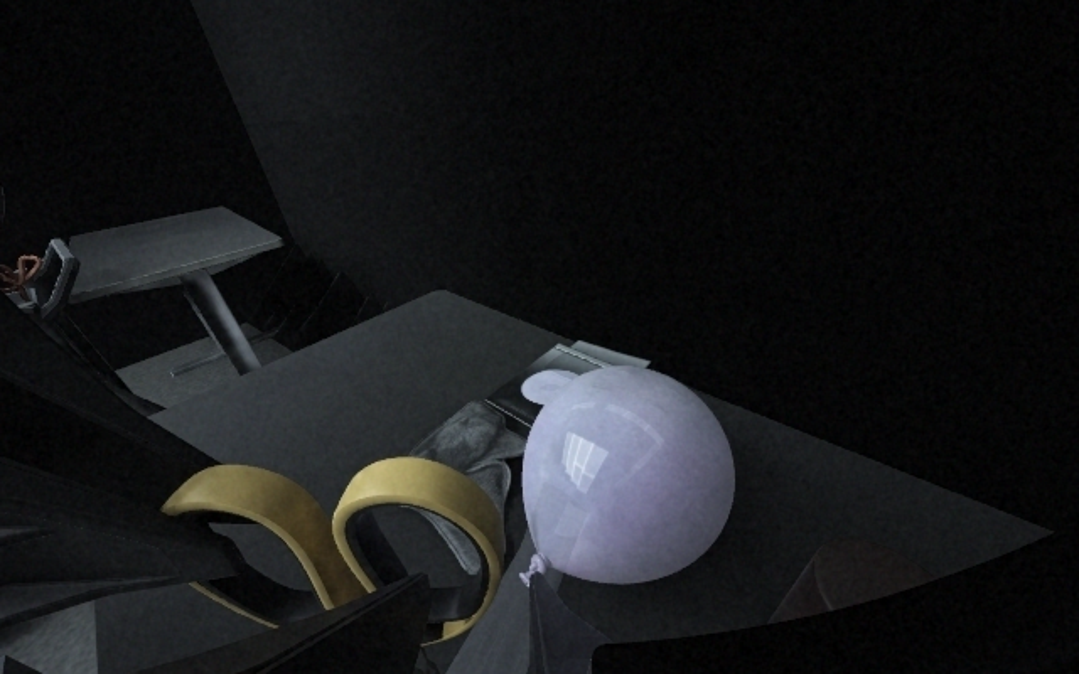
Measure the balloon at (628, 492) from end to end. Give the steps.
Physical size ≈ 15.5 cm
Endpoints: (628, 366), (628, 582)
Size in pixels = 582 − 366 = 216 px
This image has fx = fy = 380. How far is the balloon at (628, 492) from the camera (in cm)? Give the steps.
Depth = focal length × physical size / size in pixels = 380 × 15.5 / 216 = 27.3 cm
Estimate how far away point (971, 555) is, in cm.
32.5
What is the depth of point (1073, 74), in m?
0.413
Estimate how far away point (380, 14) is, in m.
1.111
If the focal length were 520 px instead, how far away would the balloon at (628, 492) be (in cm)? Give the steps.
Depth = focal length × physical size / size in pixels = 520 × 15.5 / 216 = 37.3 cm
